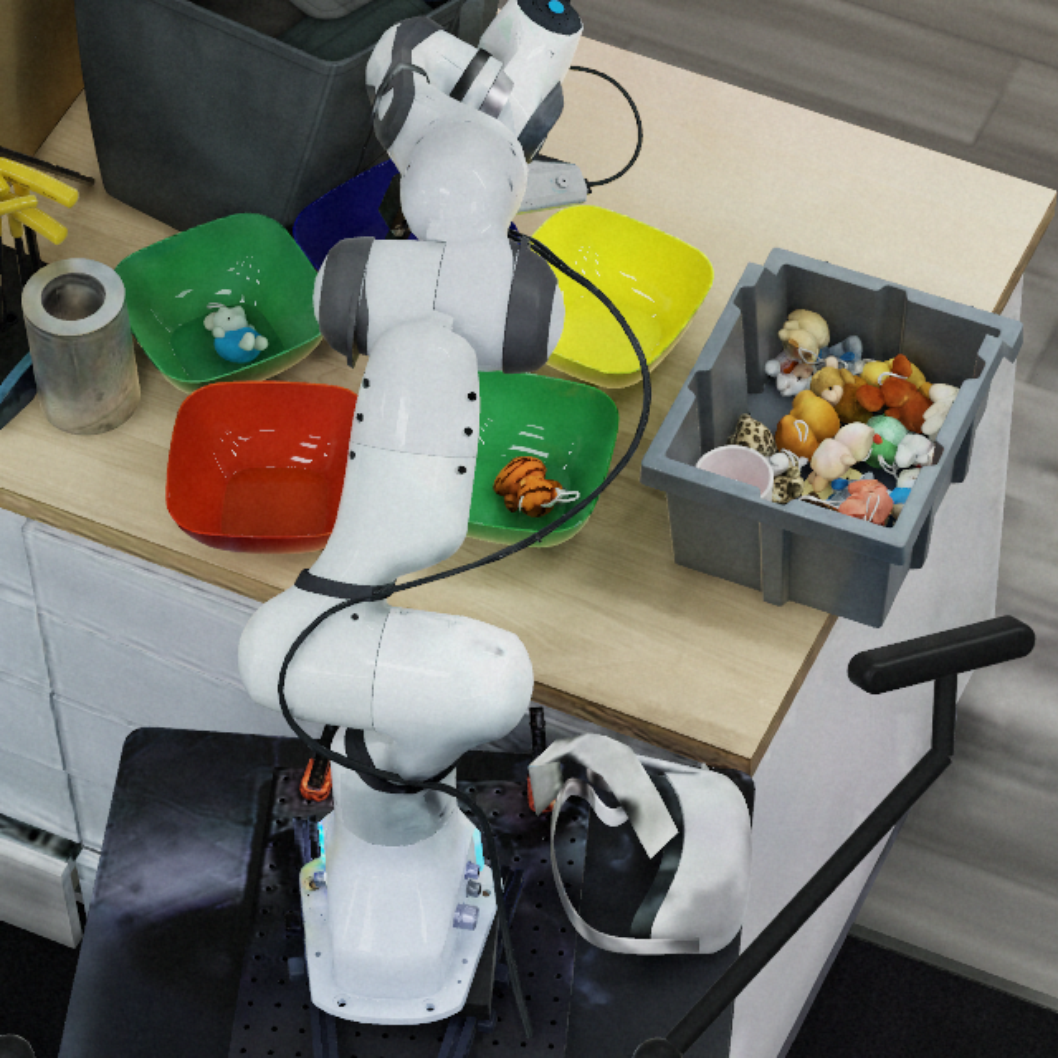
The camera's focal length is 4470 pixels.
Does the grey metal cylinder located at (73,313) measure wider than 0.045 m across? yes
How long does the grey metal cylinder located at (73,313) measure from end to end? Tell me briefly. The real-world length of the grey metal cylinder located at (73,313) comes to approximately 0.18 m.
